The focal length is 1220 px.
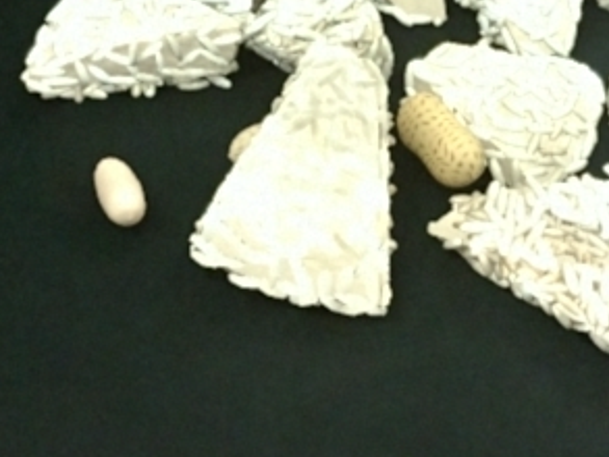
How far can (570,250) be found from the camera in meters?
0.19

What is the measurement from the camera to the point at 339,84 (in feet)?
0.63

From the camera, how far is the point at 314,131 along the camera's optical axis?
0.617 ft

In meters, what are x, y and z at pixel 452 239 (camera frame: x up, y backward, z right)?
(-0.002, -0.192, 0.023)

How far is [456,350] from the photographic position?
18.5cm

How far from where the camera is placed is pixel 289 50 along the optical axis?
209 millimetres

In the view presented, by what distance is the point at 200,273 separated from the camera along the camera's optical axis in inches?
7.60

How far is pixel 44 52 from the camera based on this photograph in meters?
0.21

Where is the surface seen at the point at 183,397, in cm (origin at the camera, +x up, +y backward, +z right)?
(-2.4, -18.0, -1.7)

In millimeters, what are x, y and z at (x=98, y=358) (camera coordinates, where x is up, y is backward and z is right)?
(-19, -184, -30)

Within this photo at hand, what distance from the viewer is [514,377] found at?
0.18 meters

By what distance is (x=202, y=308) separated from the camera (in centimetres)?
18.9

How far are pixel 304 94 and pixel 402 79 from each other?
0.113ft
